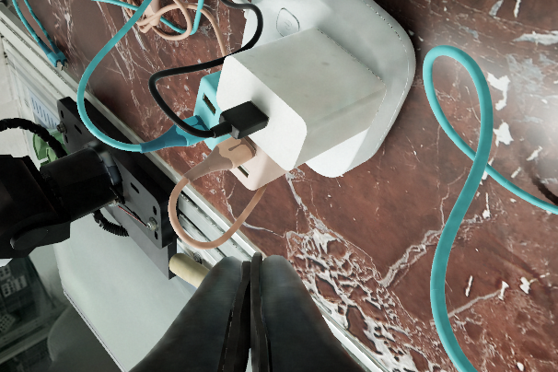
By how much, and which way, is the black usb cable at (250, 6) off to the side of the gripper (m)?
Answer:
0.005 left
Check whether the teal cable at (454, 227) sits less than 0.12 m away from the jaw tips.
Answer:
Yep.
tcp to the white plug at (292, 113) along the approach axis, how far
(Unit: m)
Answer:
0.152
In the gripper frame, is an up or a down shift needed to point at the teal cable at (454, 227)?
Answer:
down
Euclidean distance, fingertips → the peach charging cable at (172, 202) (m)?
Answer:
0.179
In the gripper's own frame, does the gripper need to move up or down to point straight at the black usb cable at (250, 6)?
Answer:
down
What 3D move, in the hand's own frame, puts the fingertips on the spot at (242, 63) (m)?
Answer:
0.007 left, 0.024 down, 0.174 forward
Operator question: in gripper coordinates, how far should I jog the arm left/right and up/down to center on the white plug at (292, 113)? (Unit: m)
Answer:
0.014 right, 0.038 down
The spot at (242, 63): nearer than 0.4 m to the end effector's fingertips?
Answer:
Yep.
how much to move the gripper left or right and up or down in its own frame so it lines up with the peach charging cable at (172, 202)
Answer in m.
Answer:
0.039 left, 0.083 down
